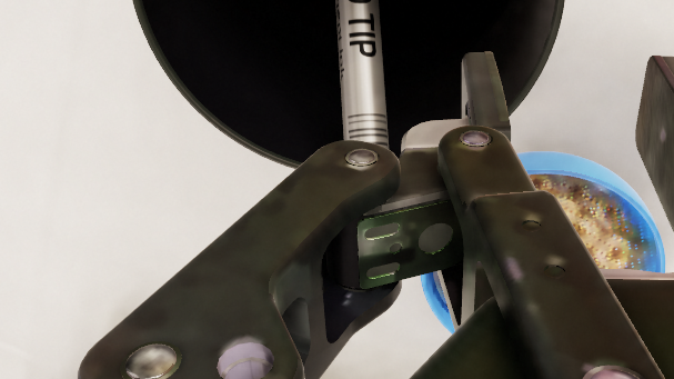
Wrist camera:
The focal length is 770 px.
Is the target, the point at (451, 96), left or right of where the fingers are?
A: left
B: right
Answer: A
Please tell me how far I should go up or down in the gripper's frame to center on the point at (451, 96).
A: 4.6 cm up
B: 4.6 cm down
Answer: B
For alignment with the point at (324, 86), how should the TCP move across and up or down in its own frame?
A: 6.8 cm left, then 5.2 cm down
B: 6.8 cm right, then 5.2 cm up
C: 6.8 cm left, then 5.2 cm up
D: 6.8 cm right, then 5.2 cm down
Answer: A
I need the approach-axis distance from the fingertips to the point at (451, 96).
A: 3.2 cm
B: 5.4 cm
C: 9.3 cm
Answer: C
